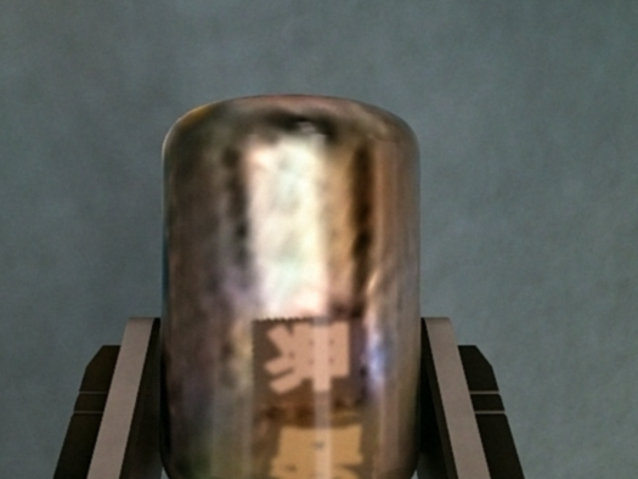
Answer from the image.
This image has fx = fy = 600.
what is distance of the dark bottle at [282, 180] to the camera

9.5 cm

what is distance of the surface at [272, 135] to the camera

9.5 cm

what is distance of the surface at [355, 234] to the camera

9.7 cm

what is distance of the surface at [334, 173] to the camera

9.6 cm

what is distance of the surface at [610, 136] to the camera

36.5 cm

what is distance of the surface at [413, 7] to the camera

30.2 cm

